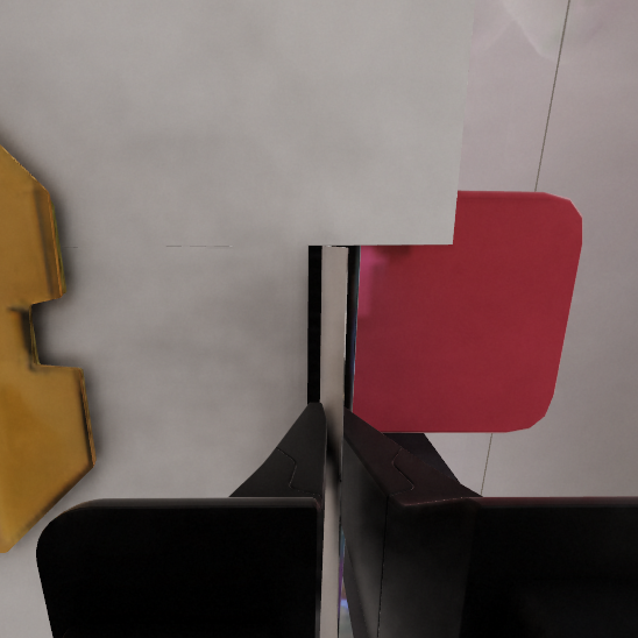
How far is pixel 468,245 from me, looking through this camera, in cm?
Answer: 43.3 centimeters
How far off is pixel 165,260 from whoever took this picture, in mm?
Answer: 112 millimeters
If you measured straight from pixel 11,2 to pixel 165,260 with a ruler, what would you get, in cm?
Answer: 8.4 centimeters
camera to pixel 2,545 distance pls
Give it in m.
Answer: 0.123 meters
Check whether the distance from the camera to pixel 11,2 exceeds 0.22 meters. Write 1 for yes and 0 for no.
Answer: 0
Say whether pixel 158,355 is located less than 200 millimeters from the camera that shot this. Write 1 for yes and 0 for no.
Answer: 1
